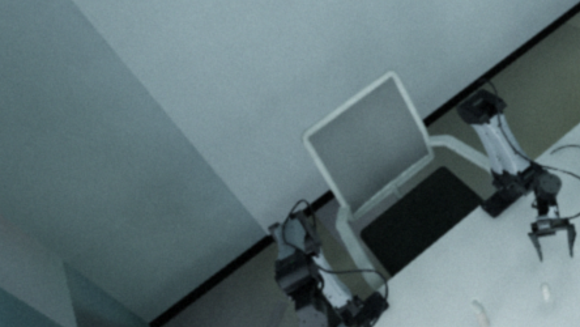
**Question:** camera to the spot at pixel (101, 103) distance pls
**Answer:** 242 cm

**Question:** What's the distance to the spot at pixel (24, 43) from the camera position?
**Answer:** 221 cm

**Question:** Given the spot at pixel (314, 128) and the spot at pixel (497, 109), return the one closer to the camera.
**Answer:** the spot at pixel (497, 109)

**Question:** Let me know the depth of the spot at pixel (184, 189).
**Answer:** 276 cm

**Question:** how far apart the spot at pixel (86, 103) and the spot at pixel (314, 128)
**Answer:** 93 cm

